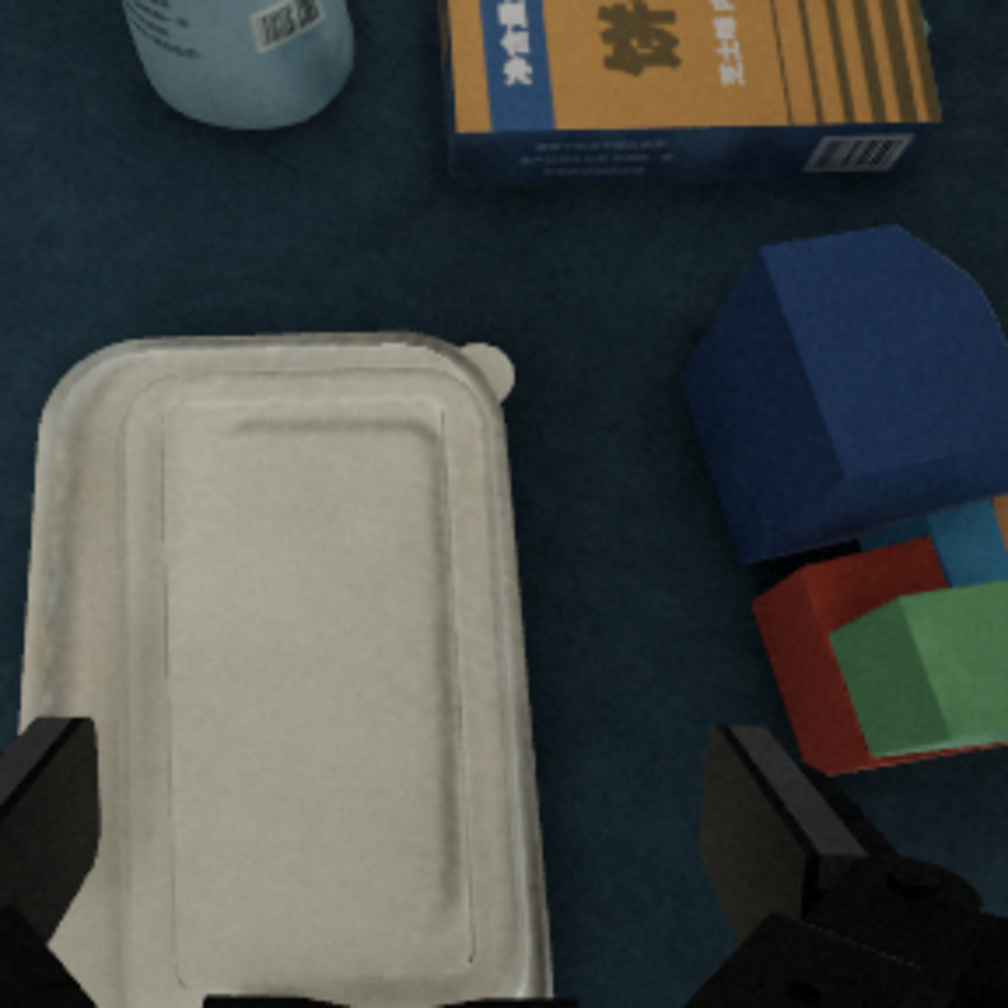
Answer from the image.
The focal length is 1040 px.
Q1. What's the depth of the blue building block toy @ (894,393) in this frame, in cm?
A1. Around 24.2 cm

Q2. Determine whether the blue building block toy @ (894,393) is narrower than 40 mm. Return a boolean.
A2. False

